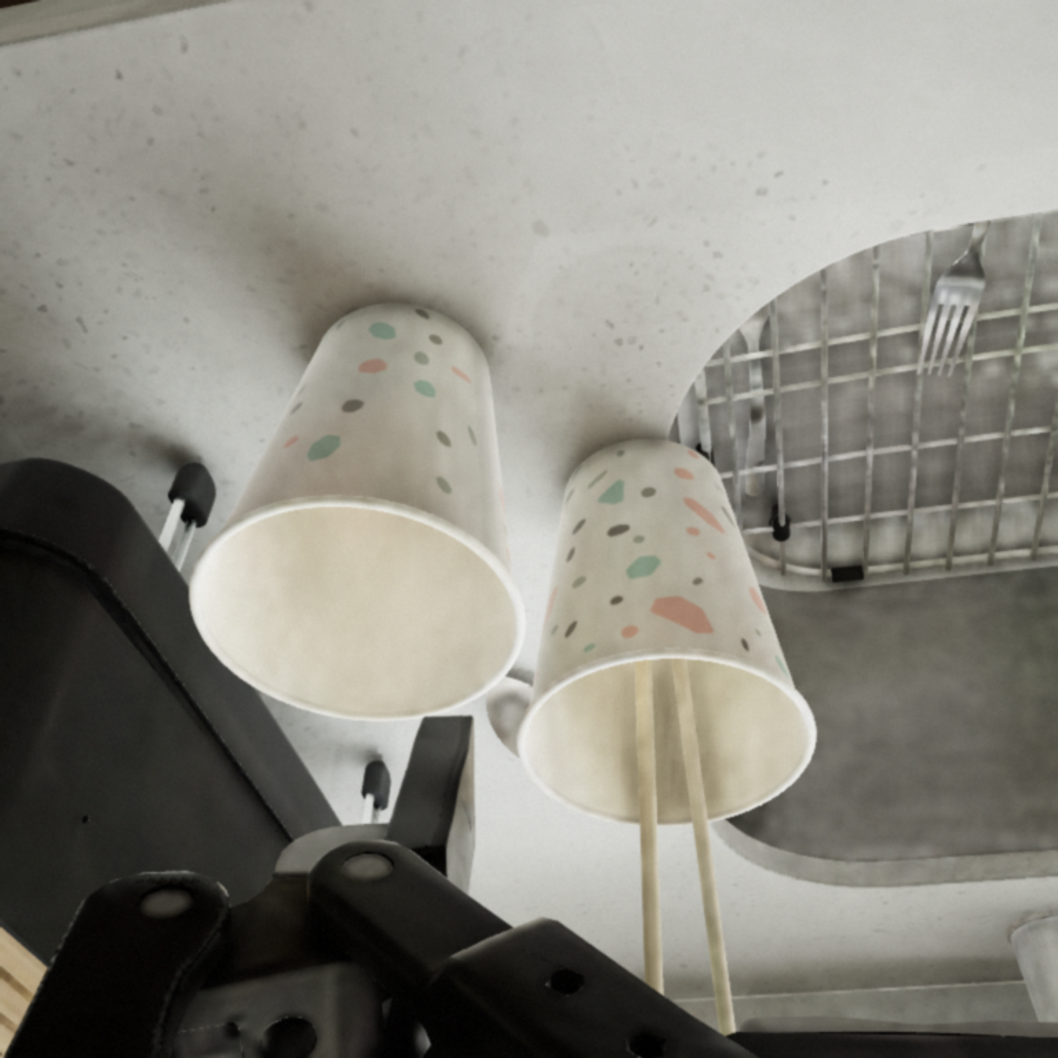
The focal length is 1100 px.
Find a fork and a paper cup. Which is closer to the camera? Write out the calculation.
Fork: pixel (959, 276), depth ≈ 58.2 cm
Paper cup: pixel (405, 593), depth ≈ 35.0 cm
Depths: 35.0 < 58.2
Answer: paper cup
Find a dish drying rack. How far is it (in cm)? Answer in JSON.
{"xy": [243, 725], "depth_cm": 38.4}
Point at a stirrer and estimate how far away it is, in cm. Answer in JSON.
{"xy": [728, 1020], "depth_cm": 33.5}
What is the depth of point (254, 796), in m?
0.386
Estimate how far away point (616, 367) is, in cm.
36.8
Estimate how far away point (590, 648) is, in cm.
31.3
